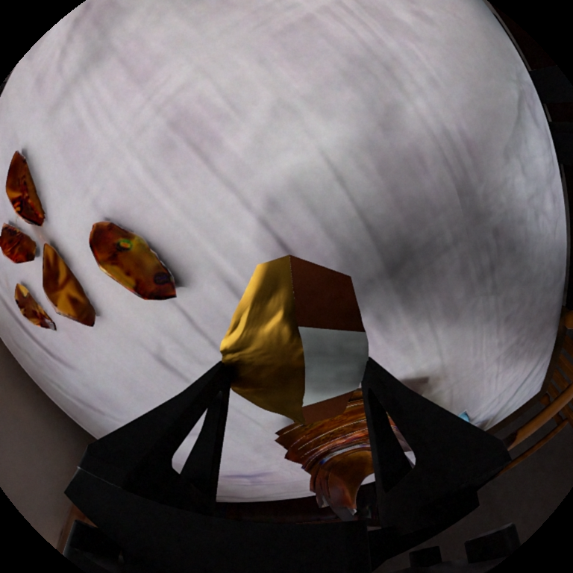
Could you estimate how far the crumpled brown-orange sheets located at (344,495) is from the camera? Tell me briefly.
Close to 224 millimetres.
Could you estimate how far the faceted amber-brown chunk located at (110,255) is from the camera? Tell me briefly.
Close to 135 millimetres.
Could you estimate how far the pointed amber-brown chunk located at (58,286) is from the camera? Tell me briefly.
Close to 155 millimetres.
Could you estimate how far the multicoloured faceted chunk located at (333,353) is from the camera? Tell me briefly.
Close to 98 millimetres.
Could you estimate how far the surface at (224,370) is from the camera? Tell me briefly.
Close to 106 millimetres.
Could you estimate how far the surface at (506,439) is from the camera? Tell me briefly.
Close to 297 millimetres.
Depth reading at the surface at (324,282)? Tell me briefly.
Around 86 millimetres.
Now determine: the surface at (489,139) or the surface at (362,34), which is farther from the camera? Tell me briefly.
The surface at (489,139) is the more distant one.
